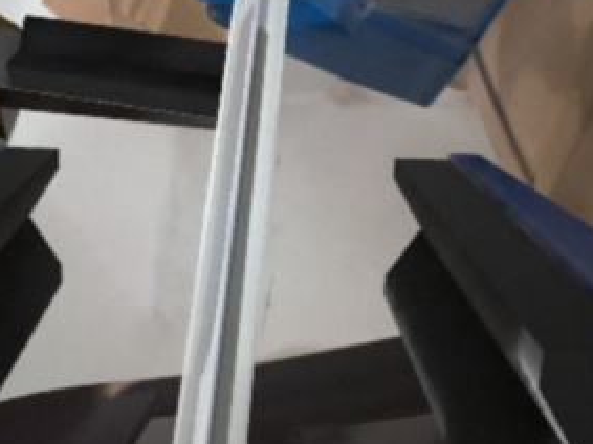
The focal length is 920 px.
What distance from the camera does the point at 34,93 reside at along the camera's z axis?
0.815ft

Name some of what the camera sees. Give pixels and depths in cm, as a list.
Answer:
- comb packet [218, 302]: 13.2 cm

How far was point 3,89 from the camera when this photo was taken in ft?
0.815

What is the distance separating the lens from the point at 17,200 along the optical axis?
4.09 inches

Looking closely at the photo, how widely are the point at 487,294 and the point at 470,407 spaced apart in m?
0.015

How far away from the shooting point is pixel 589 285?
3.08 inches

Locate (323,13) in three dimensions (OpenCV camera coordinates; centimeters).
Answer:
(1.2, -9.3, 41.6)

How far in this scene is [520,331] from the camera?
0.071 m

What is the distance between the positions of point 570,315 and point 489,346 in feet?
0.071

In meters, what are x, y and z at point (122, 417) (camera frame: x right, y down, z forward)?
(-0.146, 0.164, 0.761)

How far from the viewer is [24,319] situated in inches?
4.32

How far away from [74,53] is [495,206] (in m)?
0.174

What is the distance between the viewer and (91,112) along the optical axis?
0.829ft

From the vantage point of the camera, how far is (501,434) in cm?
8.2
